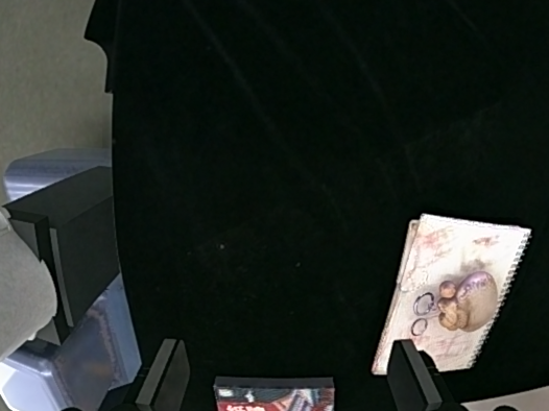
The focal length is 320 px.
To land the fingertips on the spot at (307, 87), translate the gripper 18 millimetres right, 117 millimetres up and 178 millimetres forward.
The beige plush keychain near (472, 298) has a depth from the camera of 280 millimetres.
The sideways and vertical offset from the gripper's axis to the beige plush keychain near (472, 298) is 185 millimetres right and 70 millimetres down.
